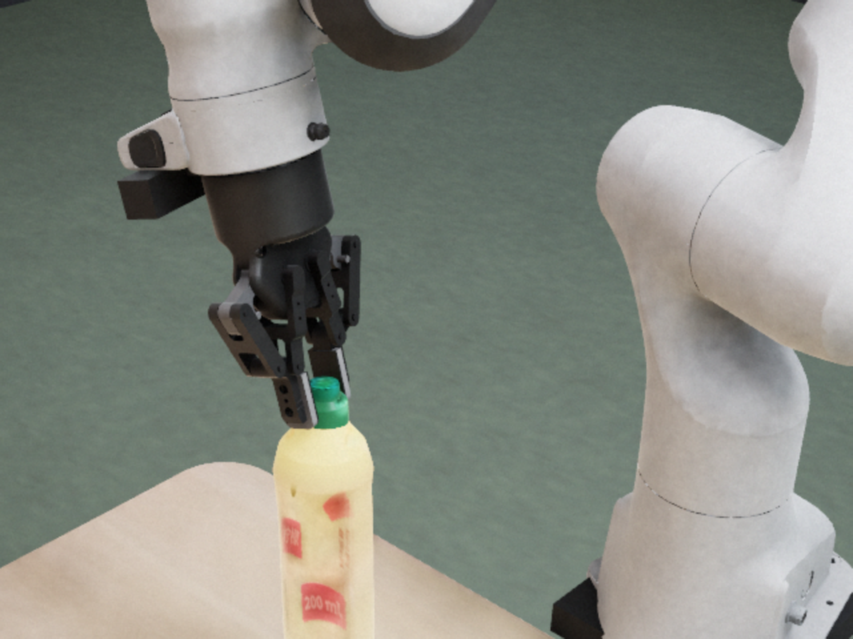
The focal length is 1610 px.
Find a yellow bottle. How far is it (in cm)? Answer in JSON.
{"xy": [335, 551], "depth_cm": 104.2}
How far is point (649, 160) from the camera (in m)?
1.053
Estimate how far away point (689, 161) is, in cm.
103.2
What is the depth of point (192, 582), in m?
1.258
